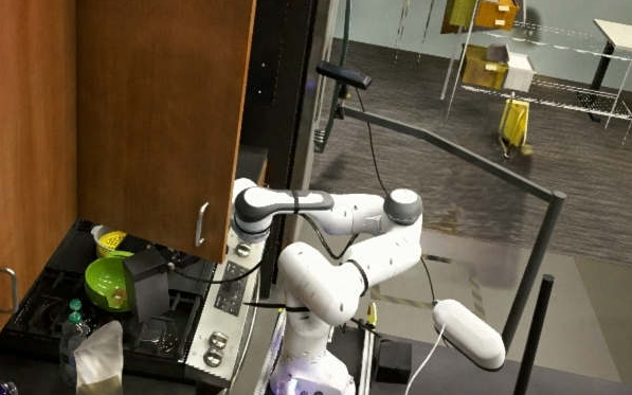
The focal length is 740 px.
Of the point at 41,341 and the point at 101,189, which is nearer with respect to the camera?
the point at 101,189

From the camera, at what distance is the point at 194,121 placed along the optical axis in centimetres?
154.7

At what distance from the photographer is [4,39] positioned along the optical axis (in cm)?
120.9

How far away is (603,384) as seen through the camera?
6.997 feet

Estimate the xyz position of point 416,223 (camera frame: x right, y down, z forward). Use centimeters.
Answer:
(26.0, 6.9, 191.4)

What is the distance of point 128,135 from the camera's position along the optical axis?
5.295ft

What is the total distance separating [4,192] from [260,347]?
2283 millimetres

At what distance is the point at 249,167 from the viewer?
313.8 centimetres

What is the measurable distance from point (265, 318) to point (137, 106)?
87.59 inches

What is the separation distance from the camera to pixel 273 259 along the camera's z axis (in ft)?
11.877

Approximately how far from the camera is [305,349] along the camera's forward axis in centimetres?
180.9

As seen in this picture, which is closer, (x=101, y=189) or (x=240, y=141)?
(x=101, y=189)

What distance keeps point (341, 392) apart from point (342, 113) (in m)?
0.780

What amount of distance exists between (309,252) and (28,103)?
0.731 meters

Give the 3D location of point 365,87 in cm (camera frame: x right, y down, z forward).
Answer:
(13.8, -30.5, 204.4)

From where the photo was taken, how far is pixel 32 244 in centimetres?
150.0

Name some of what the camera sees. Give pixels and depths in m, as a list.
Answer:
- green bowl (111, 280): 2.179 m
- grate (61, 279): 2.199 m

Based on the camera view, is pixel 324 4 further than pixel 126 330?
Yes
